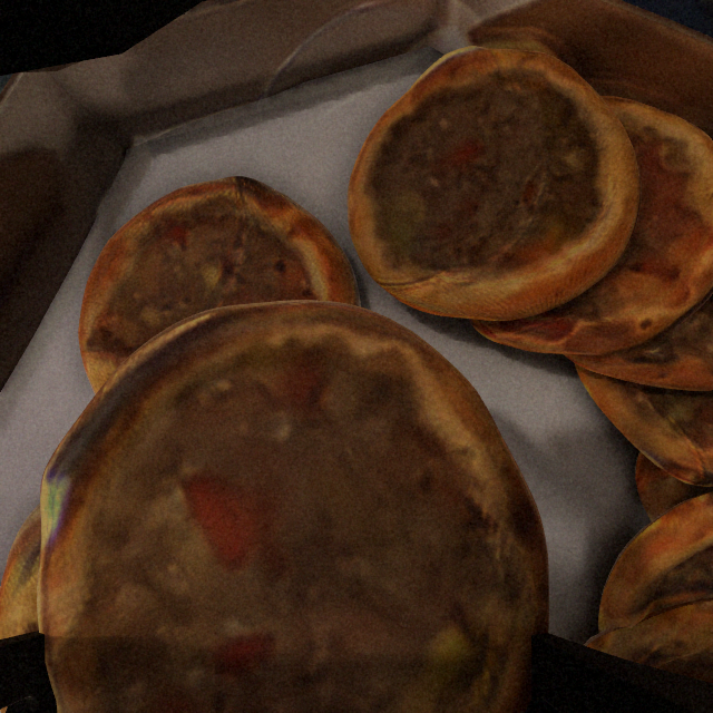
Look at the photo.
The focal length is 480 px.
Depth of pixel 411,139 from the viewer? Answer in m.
0.180 meters
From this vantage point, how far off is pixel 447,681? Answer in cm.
9.1 centimeters
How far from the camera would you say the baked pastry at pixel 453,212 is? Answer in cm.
16.9 centimeters
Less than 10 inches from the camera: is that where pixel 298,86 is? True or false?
true
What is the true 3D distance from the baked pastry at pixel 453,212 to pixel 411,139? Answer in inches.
1.4 inches
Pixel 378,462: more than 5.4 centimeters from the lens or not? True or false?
true
